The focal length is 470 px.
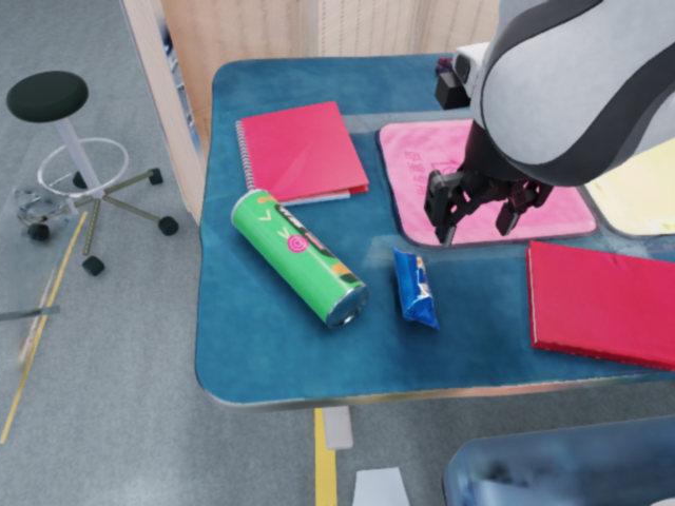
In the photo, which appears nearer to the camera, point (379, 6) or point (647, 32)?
point (647, 32)

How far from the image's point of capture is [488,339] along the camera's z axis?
0.583 m

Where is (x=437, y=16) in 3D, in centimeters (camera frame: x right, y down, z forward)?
(28.0, -66.8, 134.7)

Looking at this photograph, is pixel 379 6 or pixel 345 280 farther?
pixel 379 6

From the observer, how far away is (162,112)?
1.285 metres

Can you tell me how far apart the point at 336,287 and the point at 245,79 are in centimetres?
56.7

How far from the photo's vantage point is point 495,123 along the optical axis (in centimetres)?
27.6

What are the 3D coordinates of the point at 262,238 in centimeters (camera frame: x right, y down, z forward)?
(-9.7, -1.8, 60.3)

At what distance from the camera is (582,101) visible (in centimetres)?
23.2

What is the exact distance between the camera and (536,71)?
0.799 ft

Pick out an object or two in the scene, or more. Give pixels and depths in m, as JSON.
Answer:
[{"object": "red spiral notebook", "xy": [288, 162], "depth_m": 0.752}, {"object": "red hardback notebook", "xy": [609, 316], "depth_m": 0.587}, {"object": "stool", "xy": [71, 93], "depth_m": 1.249}, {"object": "green chips can", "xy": [335, 300], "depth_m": 0.538}, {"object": "blue packet", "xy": [418, 290], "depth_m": 0.568}]

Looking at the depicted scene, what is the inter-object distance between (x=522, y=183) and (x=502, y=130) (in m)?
0.221

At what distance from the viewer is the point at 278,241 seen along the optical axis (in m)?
0.589

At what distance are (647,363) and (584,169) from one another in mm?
417

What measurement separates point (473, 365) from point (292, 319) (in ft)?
0.729

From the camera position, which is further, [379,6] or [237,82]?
[379,6]

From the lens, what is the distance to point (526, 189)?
0.530 m

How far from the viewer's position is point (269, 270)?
638 mm
